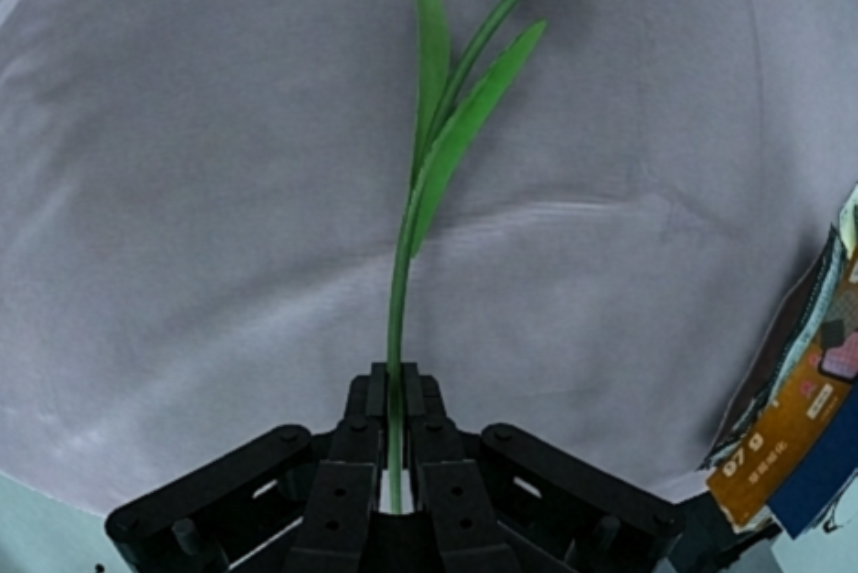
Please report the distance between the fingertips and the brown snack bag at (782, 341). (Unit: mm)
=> 262 mm, roughly.
